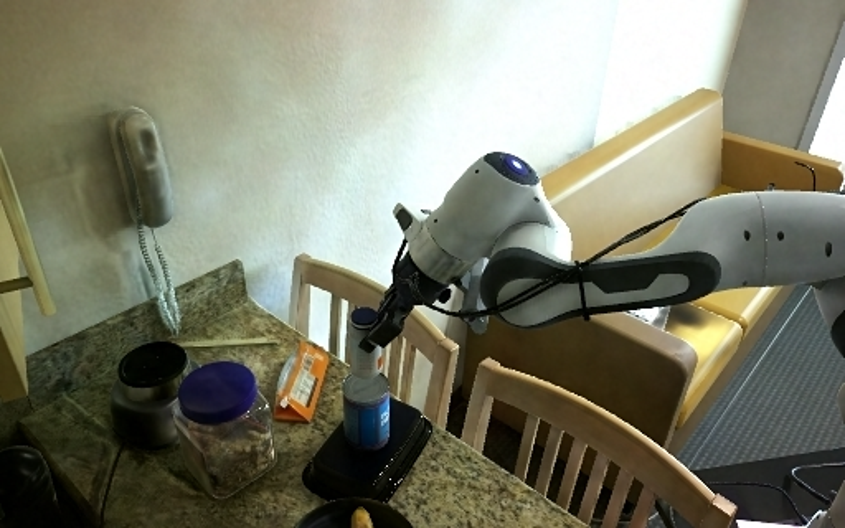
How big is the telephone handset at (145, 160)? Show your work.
Actual size ≈ 20.9 cm
Edges: (134, 112), (162, 225)
Size in pixels = √((162 − 134)² + (225 − 112)²) = 116 px
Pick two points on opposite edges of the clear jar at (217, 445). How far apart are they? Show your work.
Actual size ≈ 14.3 cm
Edges: (181, 451), (273, 438)
Size in pixels = √((273 − 181)² + (451 − 438)²) = 93 px
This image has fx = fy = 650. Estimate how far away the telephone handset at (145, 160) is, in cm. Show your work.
Depth = focal length × actual size / size in pixels = 650 × 20.9 / 116 = 117.1 cm
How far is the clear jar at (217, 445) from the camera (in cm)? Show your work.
Depth = focal length × actual size / size in pixels = 650 × 14.3 / 93 = 99.9 cm
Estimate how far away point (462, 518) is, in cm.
100.3
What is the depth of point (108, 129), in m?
1.090
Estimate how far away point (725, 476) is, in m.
1.367
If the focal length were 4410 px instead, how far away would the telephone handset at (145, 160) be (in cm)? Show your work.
Depth = focal length × actual size / size in pixels = 4410 × 20.9 / 116 = 794.6 cm
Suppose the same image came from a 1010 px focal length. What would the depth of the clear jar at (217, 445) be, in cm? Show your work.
Depth = focal length × actual size / size in pixels = 1010 × 14.3 / 93 = 155.3 cm
